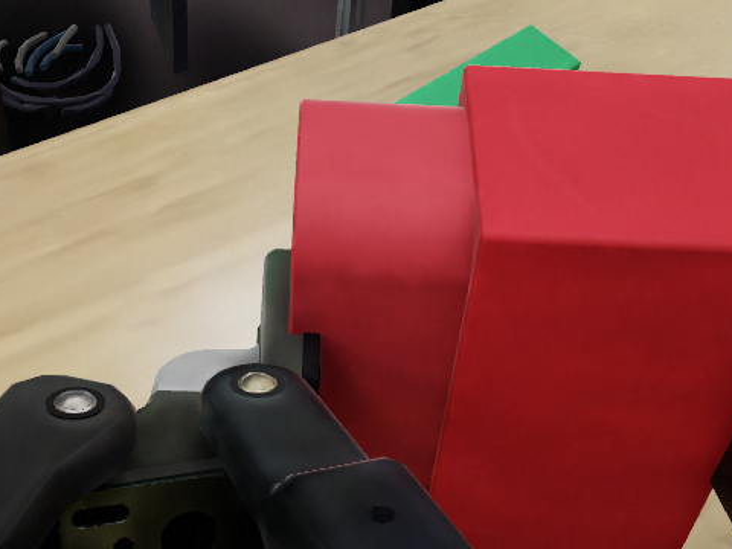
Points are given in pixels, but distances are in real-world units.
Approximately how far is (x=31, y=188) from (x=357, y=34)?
12.4 centimetres

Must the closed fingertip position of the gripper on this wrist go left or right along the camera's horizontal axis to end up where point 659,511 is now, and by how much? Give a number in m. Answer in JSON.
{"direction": "right", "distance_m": 0.021}

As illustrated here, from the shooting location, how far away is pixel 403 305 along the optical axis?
133mm

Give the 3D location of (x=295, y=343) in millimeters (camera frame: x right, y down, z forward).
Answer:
(-8, 8, 134)

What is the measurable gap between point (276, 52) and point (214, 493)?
5.445 feet

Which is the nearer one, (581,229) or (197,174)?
(581,229)

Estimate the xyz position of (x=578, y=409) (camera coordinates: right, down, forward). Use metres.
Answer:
(0.027, 0.017, 0.145)

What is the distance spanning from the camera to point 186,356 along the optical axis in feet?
0.44

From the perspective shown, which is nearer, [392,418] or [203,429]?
[203,429]

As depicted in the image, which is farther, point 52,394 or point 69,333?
point 69,333

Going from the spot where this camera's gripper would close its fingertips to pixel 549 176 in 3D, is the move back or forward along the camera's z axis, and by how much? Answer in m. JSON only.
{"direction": "back", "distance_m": 0.041}

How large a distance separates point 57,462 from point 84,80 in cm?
161.3

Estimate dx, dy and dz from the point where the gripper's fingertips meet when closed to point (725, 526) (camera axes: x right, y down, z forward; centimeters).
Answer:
(5.8, 4.8, 8.1)

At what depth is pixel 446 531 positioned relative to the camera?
92 millimetres

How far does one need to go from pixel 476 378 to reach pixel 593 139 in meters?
0.03

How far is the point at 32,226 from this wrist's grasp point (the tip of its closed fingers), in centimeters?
16.9

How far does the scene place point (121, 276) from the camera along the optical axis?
0.29 metres

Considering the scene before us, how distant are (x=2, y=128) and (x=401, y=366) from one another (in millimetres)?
675

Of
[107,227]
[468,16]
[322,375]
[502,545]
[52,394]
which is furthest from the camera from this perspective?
[468,16]

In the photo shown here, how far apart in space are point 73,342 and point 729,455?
0.559ft

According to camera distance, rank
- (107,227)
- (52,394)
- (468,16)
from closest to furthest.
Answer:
(52,394) < (107,227) < (468,16)

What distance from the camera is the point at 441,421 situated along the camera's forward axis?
14.9 cm

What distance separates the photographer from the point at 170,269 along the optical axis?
0.964 ft

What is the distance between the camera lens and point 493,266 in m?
0.13

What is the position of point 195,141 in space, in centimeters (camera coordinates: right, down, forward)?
(-4.9, -3.9, 33.2)

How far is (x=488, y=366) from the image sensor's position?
0.454 ft

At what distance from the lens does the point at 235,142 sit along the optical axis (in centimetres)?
33.3
